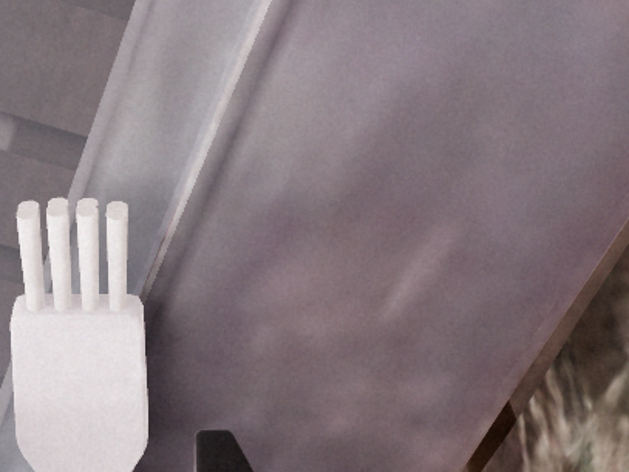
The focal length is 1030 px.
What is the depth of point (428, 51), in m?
0.101
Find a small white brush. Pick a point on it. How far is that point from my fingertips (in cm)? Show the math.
Where the fingertips would meet: pixel (79, 461), depth ≈ 11.7 cm
Small white brush: pixel (73, 345), depth ≈ 11.4 cm
Forward = object depth - fingertip depth = 11.4 - 11.7 = -0.3 cm
Right of the fingertips ≈ 0.0 cm
Down from the fingertips ≈ -1.4 cm
Straight-line distance = √(forward² + right² + down²) = √((-0.3)² + 0.0² + (-1.4)²) = 1.4 cm
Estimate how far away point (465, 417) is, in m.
0.125
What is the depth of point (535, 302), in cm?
11.7
